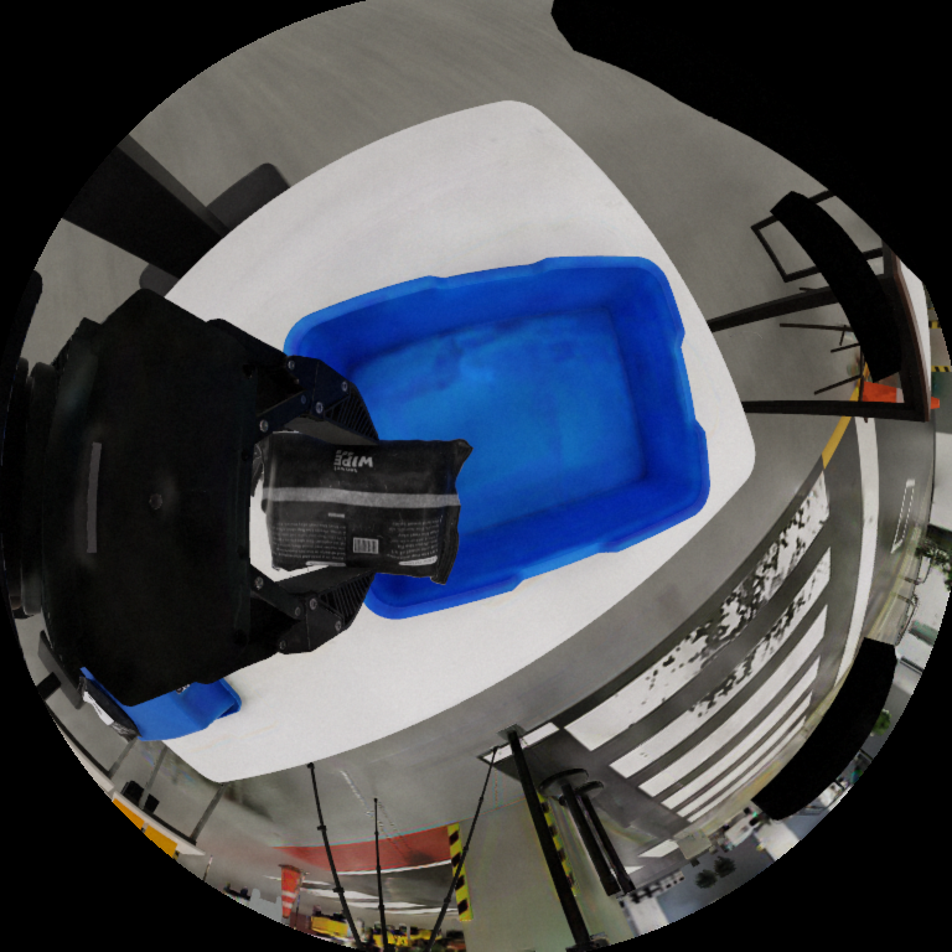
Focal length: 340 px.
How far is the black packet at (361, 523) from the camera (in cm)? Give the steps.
Real span ≈ 6.8 cm
Edges: (360, 567), (365, 445)
Span in pixels = √((365 - 360)² + (567 - 445)²) = 122 px
Depth = focal length · real span / span in pixels = 340 · 6.8 / 122 = 19.0 cm
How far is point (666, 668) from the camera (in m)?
1.358
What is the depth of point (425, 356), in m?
0.287
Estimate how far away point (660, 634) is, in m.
1.302
